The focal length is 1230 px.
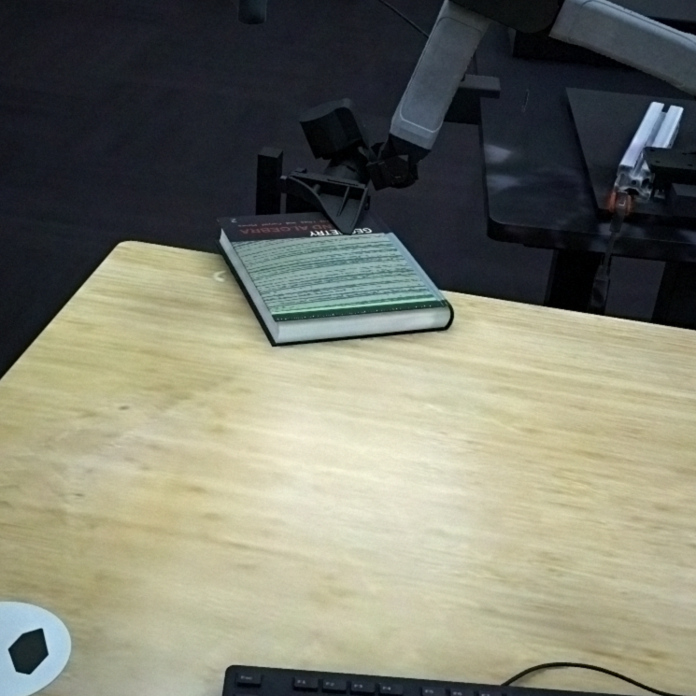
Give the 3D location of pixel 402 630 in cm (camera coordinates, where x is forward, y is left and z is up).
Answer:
(89.6, -4.0, -20.6)

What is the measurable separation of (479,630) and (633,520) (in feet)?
0.68

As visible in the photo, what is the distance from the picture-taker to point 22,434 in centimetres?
106.9

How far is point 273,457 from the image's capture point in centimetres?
107.3

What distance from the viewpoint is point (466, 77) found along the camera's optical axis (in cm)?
188.1

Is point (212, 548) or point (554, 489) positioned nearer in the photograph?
point (212, 548)

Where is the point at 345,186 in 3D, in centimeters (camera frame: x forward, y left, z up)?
(146.1, 0.3, 19.2)

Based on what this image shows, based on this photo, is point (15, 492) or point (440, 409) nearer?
point (15, 492)

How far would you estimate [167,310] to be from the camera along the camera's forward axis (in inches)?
50.73

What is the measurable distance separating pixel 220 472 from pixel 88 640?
0.22 m

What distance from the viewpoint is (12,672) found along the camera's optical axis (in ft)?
2.71

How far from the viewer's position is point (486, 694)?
0.81 meters

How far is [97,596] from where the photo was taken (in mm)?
899

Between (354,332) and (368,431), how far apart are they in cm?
17.3

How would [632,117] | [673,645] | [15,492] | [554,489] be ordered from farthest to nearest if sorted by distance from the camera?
[632,117] → [554,489] → [15,492] → [673,645]

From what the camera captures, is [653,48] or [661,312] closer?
[653,48]

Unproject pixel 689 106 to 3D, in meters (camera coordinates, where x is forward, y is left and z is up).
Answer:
(1.856, -0.517, 0.366)

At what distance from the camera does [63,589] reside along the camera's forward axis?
0.90 metres

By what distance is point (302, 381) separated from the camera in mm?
1188

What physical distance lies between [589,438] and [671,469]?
0.08 meters

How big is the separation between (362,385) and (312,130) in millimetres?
453

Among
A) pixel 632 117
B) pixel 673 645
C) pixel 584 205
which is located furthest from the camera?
pixel 632 117

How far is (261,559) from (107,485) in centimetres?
15.5
